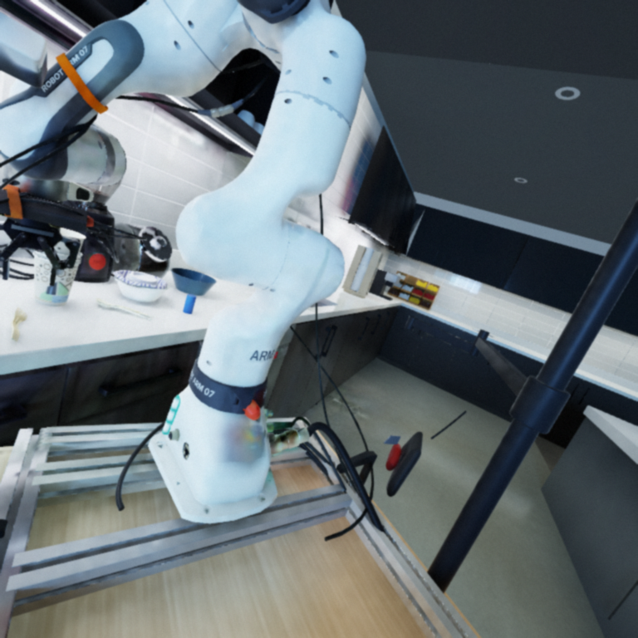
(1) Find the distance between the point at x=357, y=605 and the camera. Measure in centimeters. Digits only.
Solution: 42.0
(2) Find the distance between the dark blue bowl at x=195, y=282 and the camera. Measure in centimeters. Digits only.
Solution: 118.4
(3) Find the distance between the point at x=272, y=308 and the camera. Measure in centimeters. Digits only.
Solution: 45.1
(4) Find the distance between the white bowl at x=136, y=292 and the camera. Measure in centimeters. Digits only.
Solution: 93.8
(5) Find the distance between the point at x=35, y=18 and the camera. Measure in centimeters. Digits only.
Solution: 77.8
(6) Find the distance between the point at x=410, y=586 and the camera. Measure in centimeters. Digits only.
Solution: 44.0
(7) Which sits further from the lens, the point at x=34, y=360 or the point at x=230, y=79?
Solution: point at x=230, y=79
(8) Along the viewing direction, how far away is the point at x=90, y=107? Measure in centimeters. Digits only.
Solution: 42.0
